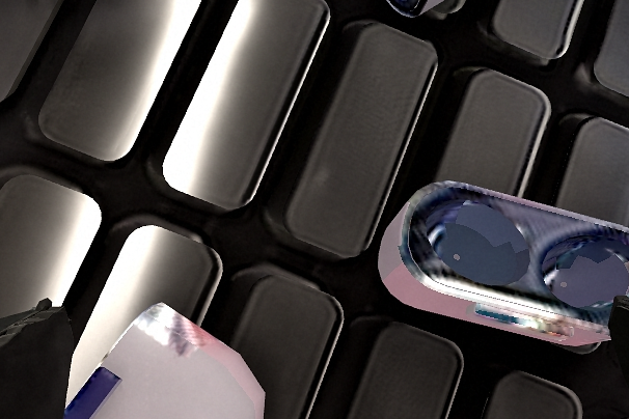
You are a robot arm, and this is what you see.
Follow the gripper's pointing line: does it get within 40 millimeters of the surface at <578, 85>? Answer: No
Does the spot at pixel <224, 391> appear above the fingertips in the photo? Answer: No.
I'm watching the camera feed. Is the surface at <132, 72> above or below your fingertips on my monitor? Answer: The surface at <132, 72> appears above the fingertips in the image.
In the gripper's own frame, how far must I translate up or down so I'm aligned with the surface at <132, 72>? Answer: The gripper should go 16 millimeters up.
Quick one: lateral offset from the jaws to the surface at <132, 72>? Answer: Something like 44 millimeters left.
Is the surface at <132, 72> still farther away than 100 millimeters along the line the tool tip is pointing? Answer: No
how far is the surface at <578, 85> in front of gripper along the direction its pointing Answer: About 102 millimeters along the axis.
